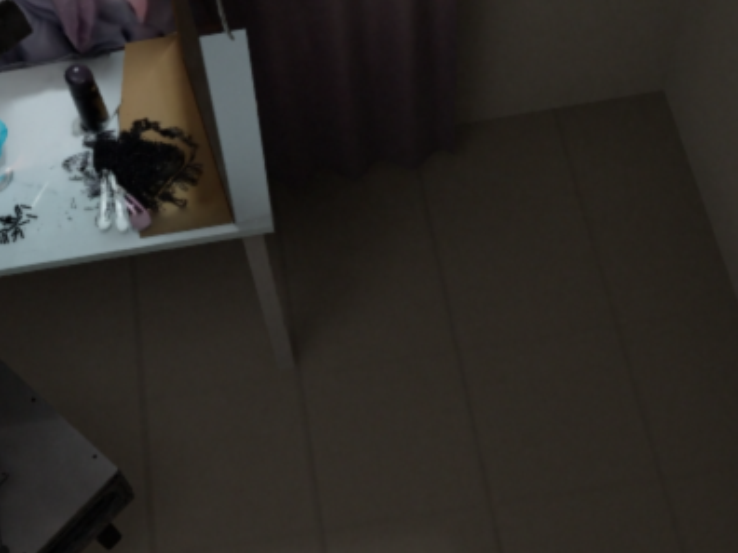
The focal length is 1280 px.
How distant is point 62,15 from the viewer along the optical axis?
103.58 inches

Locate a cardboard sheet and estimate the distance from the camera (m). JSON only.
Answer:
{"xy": [176, 67], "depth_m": 2.761}

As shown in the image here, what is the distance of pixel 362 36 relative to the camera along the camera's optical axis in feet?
9.827

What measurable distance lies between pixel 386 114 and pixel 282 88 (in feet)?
1.129

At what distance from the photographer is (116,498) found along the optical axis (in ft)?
9.210

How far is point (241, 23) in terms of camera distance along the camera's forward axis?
288.2 cm

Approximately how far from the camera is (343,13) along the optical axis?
9.383 ft

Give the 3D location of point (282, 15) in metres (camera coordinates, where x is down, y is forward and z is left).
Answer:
(-0.587, 2.857, 0.194)

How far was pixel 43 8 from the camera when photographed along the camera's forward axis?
2.677 m

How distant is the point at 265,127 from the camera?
10.643 ft

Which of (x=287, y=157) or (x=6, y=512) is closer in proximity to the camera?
(x=6, y=512)

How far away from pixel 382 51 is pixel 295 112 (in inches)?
10.96

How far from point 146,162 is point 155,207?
96 millimetres

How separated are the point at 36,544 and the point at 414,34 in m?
1.408

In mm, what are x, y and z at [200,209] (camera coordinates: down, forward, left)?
(-136, 2586, 342)

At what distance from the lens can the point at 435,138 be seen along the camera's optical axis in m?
3.430
